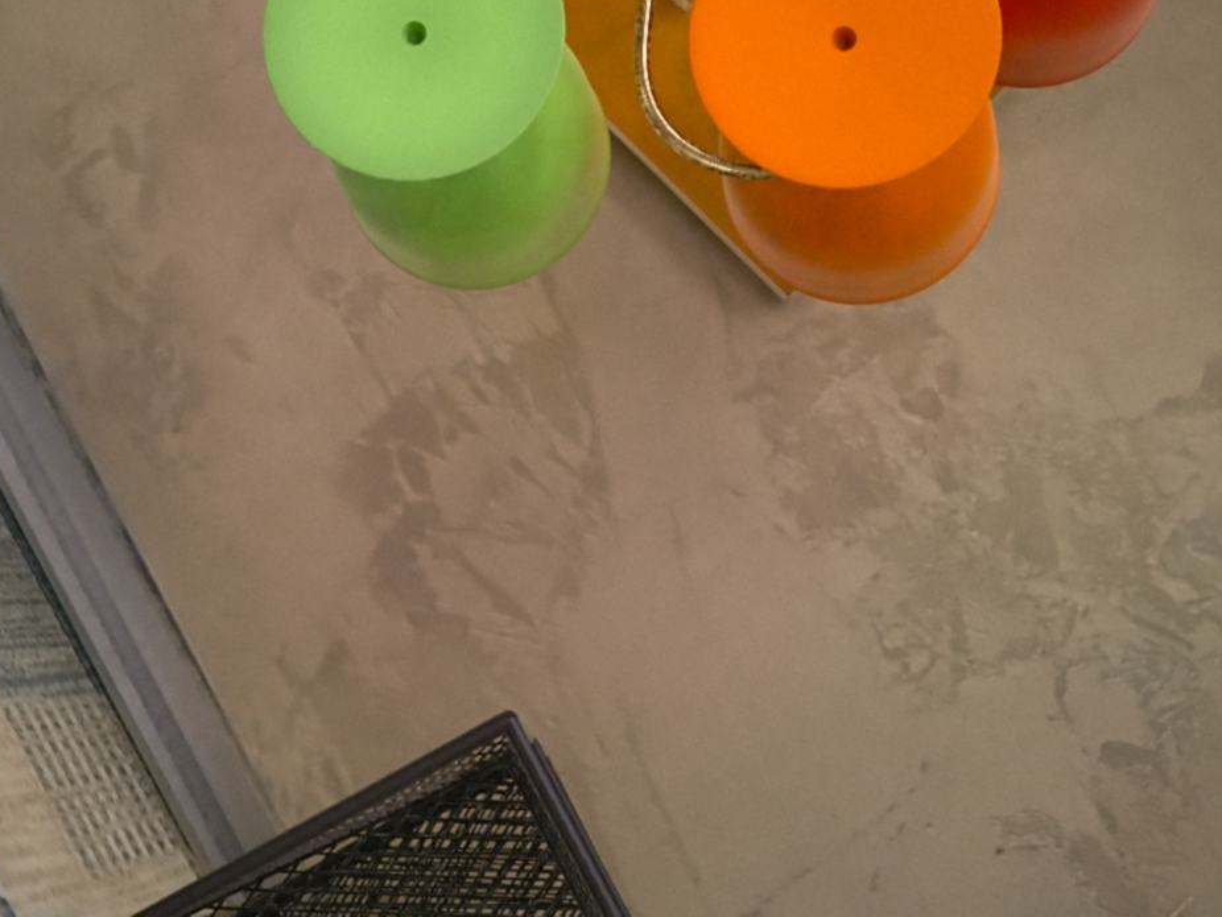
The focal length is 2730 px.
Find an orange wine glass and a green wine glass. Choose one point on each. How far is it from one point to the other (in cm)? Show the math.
Orange wine glass: pixel (826, 53), depth ≈ 66.6 cm
Green wine glass: pixel (479, 122), depth ≈ 67.2 cm
Gap in the image plane ≈ 8.6 cm
Depth gap = 67.2 − 66.6 = 0.6 cm
Total distance = √(gap in the image plane² + depth gap²) = √(8.6² + 0.6²) = 8.6 cm
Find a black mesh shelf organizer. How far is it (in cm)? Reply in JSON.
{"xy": [561, 822], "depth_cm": 61.3}
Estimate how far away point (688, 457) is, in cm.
99.2
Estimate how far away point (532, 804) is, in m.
0.659
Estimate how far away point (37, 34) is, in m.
1.046
